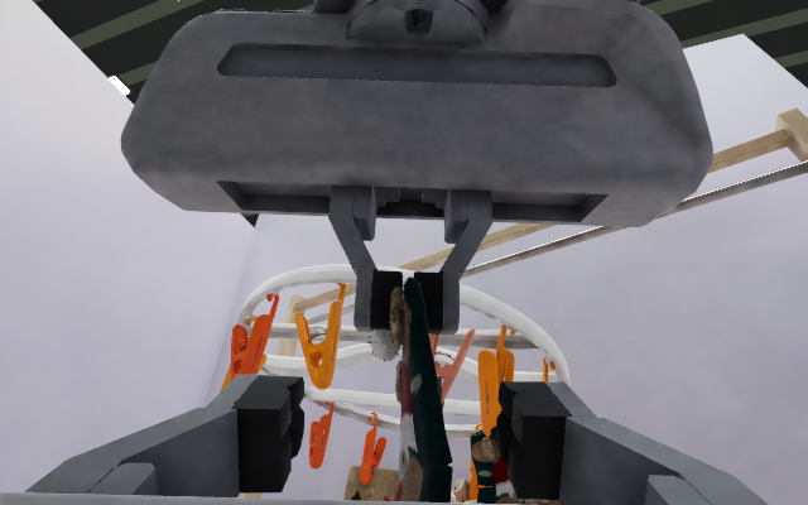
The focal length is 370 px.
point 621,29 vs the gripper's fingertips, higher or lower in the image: Higher.
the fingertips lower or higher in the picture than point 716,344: Lower.
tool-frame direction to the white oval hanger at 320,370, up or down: Down.
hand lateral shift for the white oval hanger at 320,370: Left by 2in.
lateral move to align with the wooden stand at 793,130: Right by 12in.
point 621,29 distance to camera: 5in.
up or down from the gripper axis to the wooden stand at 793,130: Up.
